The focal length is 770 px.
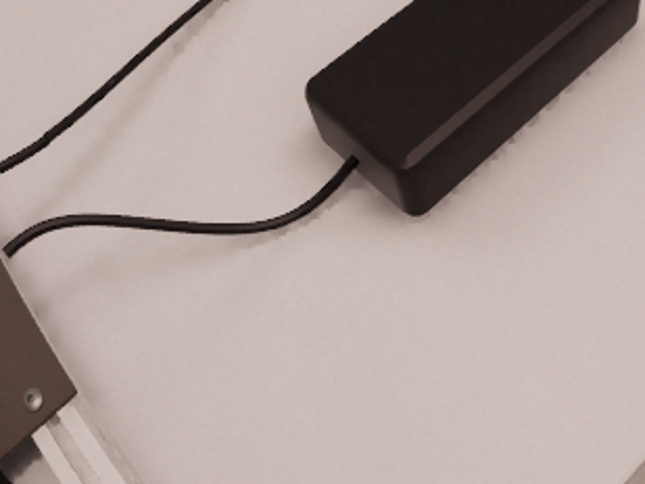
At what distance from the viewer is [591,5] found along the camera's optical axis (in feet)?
0.84

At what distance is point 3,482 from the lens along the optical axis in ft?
0.83

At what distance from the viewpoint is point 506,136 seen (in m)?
0.27

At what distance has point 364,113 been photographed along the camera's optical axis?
255mm

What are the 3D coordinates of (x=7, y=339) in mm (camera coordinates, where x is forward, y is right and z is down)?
(261, -113, 36)

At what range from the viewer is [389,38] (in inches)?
10.58

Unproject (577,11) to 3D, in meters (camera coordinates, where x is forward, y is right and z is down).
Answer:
(0.255, 0.090, -0.082)

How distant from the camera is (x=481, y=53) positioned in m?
0.26

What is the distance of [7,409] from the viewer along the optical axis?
0.814 feet

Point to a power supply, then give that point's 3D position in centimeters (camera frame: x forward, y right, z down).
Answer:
(566, 13), at (25.6, 8.6, -8.1)

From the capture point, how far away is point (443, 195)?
0.27 metres
